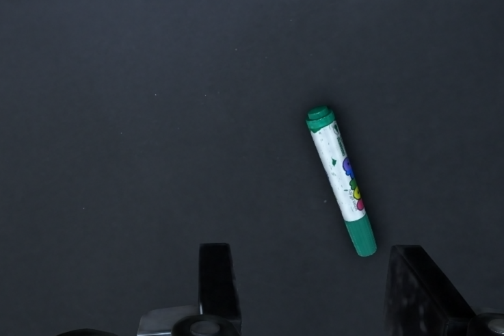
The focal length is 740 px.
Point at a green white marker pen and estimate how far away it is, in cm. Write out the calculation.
Pixel: (327, 140)
Opposite edges: (316, 106), (354, 220)
Apparent size = √((354 - 316)² + (220 - 106)²) = 120 px
True size ≈ 8.9 cm
Depth = focal length · true size / apparent size = 740 · 8.9 / 120 = 54.9 cm
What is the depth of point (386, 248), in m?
0.56
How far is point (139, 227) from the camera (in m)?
0.60
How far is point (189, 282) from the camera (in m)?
0.62
